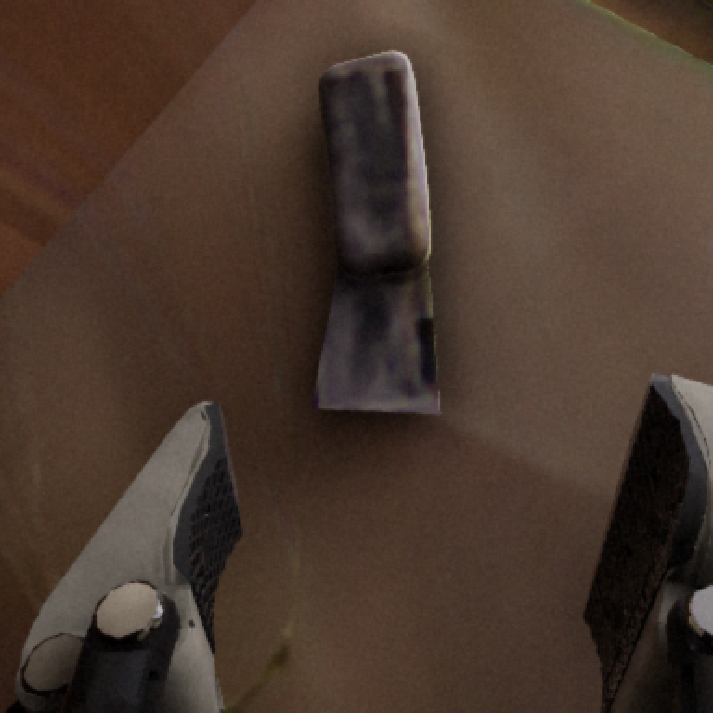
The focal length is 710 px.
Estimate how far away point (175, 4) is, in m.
0.19
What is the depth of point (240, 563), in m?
0.17
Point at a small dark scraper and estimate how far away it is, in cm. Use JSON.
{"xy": [364, 168], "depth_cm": 17.8}
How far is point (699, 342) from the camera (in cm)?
17.0
